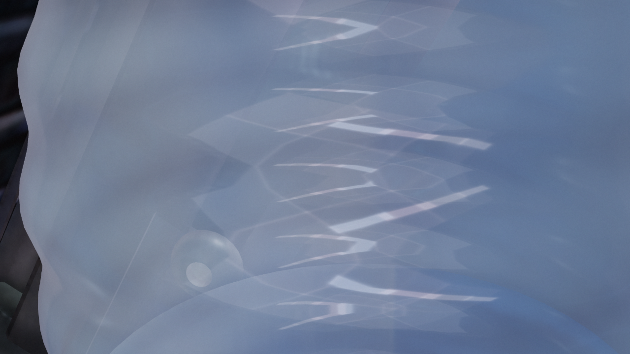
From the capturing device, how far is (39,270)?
0.127 metres

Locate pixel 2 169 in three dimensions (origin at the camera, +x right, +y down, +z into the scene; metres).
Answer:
(-0.052, -0.001, 0.117)

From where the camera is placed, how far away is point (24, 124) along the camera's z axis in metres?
0.114

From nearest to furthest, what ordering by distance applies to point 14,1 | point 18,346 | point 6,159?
point 14,1
point 6,159
point 18,346

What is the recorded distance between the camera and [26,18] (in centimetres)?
9.5

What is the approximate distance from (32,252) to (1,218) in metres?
0.014

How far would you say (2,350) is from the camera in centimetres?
13.9

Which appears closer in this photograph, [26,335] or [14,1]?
[14,1]

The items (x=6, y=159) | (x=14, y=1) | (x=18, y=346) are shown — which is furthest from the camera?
(x=18, y=346)

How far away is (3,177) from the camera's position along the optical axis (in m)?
0.119

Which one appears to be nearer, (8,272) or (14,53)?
(14,53)

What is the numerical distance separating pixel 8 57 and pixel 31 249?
0.171 feet

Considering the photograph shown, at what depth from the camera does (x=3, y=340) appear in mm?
138

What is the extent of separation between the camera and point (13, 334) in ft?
0.439

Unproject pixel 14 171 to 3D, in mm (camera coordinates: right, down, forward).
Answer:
(-52, -1, 121)

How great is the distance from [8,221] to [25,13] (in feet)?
0.172

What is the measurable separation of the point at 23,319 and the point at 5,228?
0.059 ft

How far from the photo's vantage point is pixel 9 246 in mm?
137

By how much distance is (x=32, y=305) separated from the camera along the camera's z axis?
130mm

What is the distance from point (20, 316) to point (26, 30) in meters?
0.060

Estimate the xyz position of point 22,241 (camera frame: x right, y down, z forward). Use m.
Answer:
(-0.057, 0.013, 0.137)
